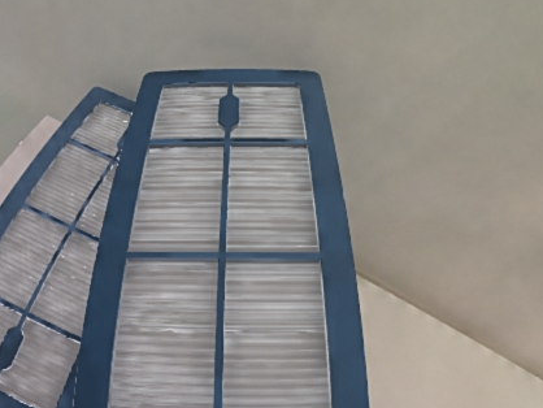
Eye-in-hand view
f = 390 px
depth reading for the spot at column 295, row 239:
13.4 cm
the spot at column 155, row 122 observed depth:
16.4 cm
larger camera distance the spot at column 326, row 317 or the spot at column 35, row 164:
the spot at column 35, row 164
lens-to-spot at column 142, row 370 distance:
10.4 cm
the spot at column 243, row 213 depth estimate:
13.9 cm
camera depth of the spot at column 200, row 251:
13.0 cm
